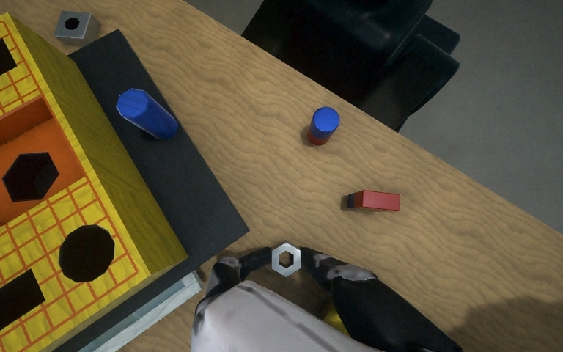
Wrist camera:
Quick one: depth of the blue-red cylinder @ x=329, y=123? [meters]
About 0.152m

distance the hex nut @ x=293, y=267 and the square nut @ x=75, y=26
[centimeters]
About 29.5cm

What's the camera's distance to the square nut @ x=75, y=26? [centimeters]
About 19.6cm

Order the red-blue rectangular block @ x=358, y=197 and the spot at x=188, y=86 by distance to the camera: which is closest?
The red-blue rectangular block @ x=358, y=197

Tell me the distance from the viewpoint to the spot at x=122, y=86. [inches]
About 5.5in

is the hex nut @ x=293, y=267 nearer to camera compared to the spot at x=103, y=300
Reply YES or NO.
NO

